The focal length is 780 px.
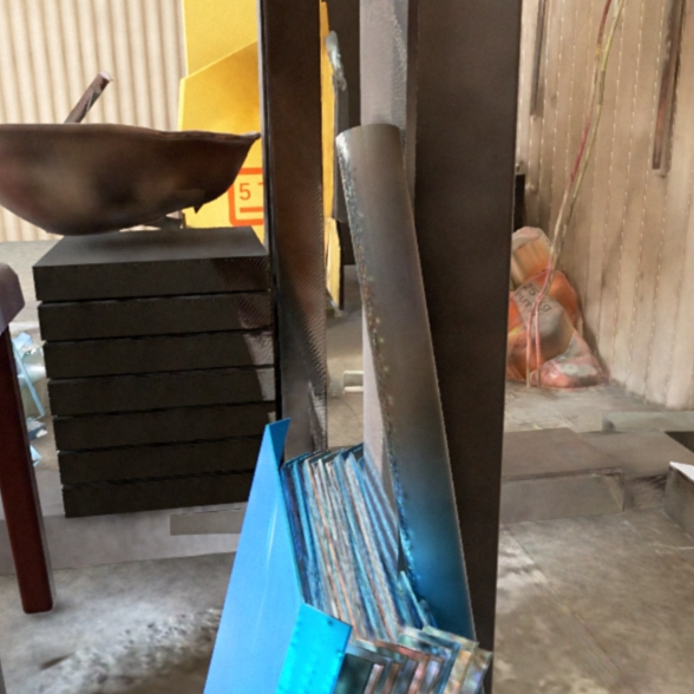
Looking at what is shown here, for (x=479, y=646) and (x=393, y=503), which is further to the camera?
(x=479, y=646)

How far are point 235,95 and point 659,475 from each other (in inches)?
58.12

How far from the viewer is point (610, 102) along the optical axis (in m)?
1.583

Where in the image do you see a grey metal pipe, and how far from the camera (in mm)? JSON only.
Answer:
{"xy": [382, 246], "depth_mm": 353}

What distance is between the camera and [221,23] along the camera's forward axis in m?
2.017

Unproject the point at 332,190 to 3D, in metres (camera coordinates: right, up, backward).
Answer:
(-0.043, 0.441, -2.199)

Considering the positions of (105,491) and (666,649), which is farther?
(105,491)

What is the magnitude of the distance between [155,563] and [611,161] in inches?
46.09

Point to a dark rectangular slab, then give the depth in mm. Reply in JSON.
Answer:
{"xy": [91, 425], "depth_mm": 918}

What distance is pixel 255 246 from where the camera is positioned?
0.964 meters

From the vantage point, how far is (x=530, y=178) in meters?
1.950

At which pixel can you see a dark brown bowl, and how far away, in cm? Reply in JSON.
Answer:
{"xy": [63, 198], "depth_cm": 85.8}

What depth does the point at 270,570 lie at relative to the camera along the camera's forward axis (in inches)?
17.10

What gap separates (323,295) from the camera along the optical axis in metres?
0.984

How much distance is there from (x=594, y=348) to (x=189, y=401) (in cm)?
107.3

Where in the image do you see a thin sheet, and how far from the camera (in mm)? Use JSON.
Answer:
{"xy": [336, 576], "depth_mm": 413}

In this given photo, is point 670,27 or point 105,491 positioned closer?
point 105,491

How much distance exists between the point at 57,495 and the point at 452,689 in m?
0.778

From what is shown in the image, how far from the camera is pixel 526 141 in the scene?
197.3cm

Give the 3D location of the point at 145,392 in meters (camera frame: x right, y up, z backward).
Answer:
(-0.240, -0.054, -0.916)

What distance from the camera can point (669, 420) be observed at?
4.272ft
